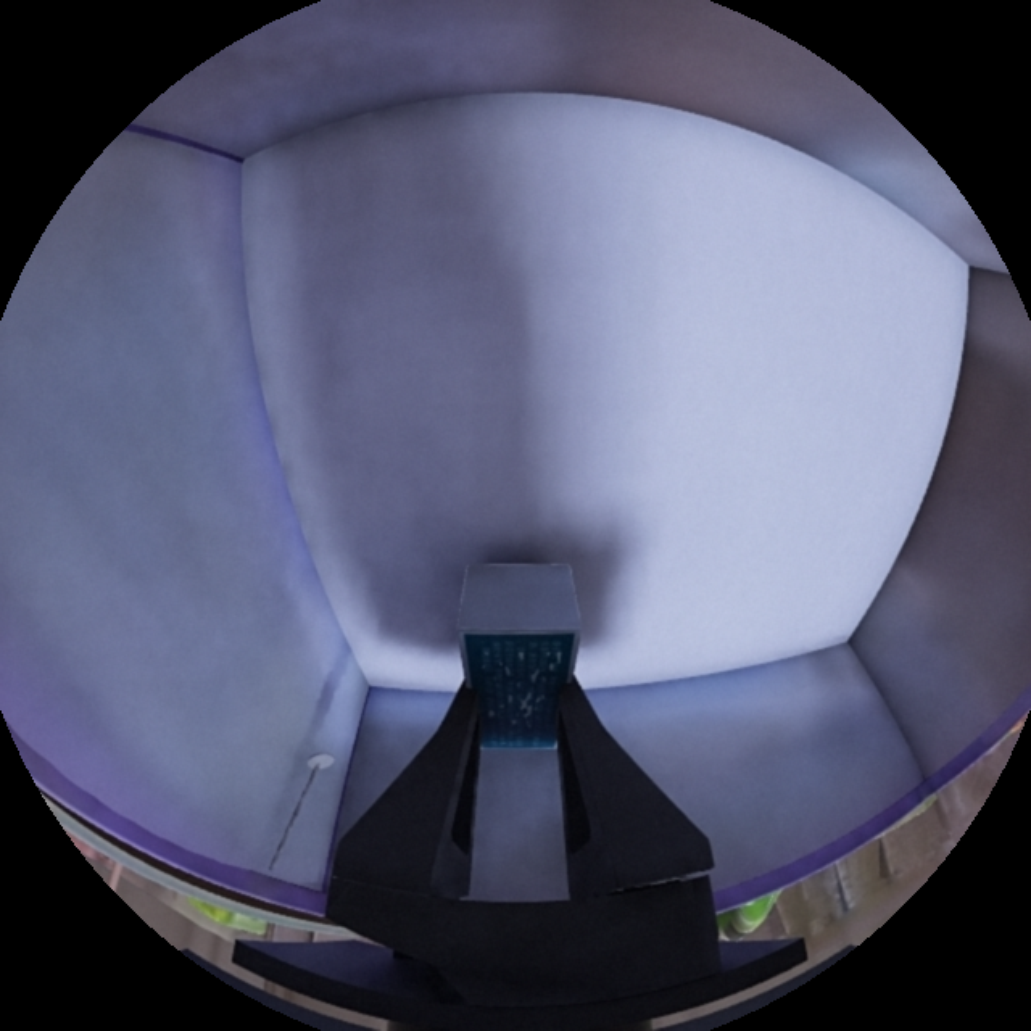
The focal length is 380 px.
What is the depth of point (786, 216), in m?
0.066
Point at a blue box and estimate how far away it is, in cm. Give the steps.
Position in the image: (501, 645)
Opposite edges: (460, 656), (576, 656)
Size in pixels = 576 - 460 = 116 px
True size: about 3.1 cm
Distance = focal length * true size / size in pixels = 380 * 3.1 / 116 = 10.2 cm
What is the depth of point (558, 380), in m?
0.098
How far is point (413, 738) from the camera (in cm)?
15.2
